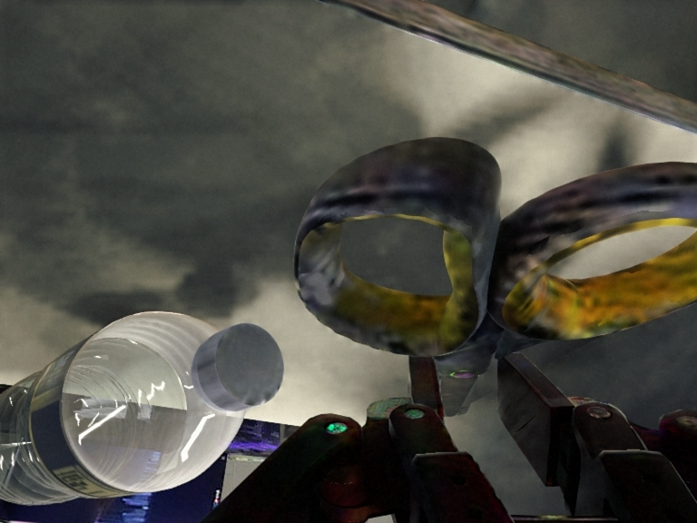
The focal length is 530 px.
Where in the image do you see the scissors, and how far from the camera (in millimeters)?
(593, 211), 86 millimeters

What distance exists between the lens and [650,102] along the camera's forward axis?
11.7 cm

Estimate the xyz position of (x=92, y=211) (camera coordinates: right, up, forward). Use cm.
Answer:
(-7.5, 1.5, 15.6)

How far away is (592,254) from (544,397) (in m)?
0.050

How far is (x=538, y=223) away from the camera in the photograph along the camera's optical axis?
9.2 cm

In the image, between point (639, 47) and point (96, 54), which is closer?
point (96, 54)

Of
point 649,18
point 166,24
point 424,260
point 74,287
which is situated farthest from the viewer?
point 649,18

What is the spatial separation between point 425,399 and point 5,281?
0.163 m

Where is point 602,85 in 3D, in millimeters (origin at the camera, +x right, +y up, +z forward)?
(54, 38, 114)

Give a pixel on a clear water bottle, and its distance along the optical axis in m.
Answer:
(144, 413), 0.165 m

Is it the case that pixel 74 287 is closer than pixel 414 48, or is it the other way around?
pixel 414 48

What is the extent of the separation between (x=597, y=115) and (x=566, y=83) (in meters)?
0.011

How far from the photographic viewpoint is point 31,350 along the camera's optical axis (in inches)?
10.16

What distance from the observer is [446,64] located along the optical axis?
0.105 m

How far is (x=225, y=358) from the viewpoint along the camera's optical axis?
156mm

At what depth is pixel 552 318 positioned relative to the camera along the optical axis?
0.122 m

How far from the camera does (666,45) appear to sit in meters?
0.209

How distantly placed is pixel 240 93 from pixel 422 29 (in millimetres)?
41

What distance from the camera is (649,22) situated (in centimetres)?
22.1
